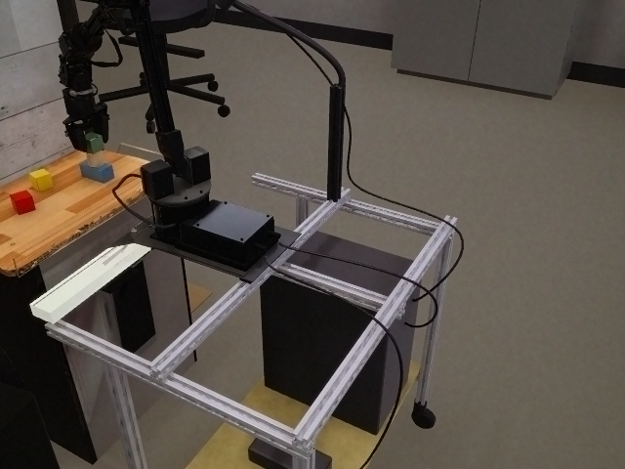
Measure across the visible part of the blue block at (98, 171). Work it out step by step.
True span ~ 6.8 cm
Edge pixels: (80, 169), (114, 174)
Span in pixels = sqrt((114 - 80)**2 + (174 - 169)**2) = 34 px
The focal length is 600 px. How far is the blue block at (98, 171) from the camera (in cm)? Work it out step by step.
Distance = focal length * true span / span in pixels = 600 * 6.8 / 34 = 120.0 cm
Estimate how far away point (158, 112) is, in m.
0.87
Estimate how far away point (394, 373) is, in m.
1.09
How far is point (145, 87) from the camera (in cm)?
284.5
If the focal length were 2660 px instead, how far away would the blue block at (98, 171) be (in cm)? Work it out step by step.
Distance = focal length * true span / span in pixels = 2660 * 6.8 / 34 = 532.0 cm
